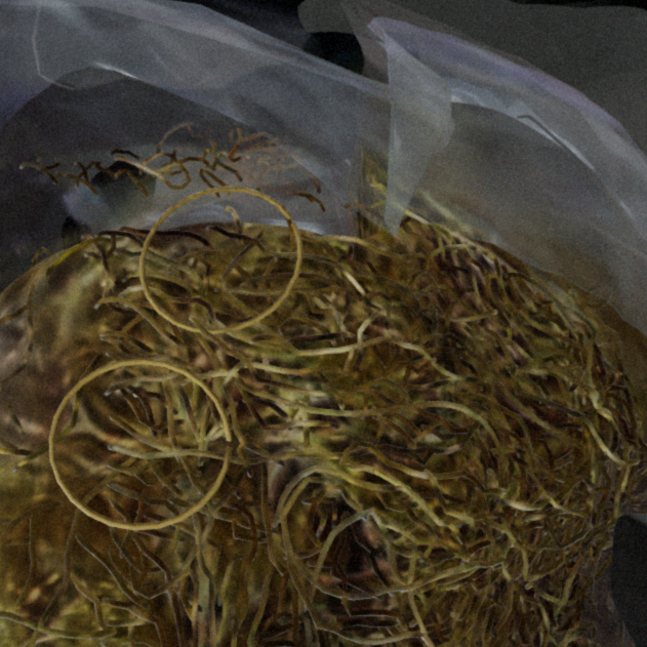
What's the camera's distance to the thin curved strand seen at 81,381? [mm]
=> It's about 123 millimetres away.
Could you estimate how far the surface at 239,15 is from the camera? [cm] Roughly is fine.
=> That's 16 centimetres.
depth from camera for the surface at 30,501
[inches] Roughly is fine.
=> I'd estimate 5 inches.
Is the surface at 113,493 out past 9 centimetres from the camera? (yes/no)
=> Yes
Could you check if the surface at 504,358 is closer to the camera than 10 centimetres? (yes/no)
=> No
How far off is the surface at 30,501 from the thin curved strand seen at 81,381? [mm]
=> Just about 23 millimetres.
